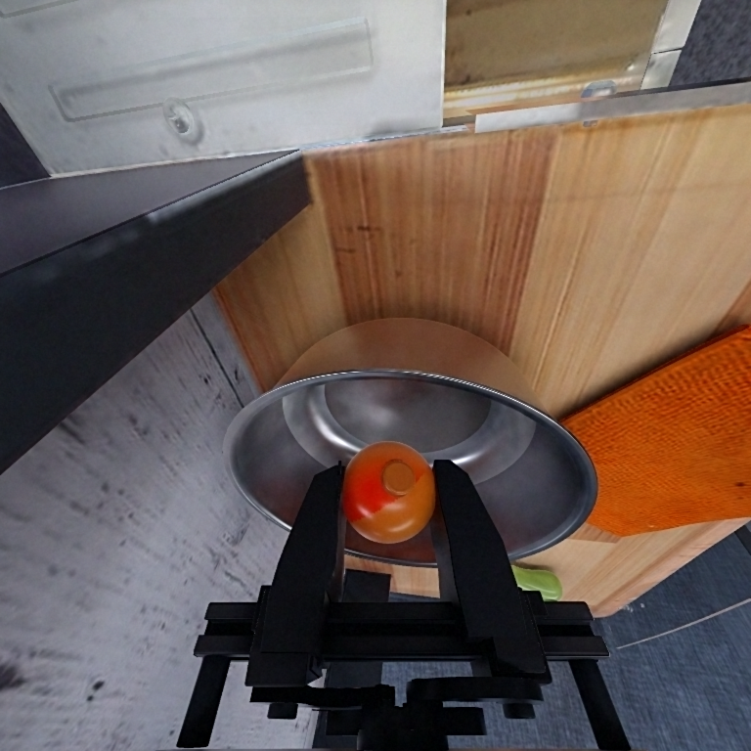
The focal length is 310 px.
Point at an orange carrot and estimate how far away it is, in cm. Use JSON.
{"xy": [380, 479], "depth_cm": 9.5}
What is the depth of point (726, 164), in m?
0.074
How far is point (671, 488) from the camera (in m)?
0.141
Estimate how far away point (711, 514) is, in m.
0.147
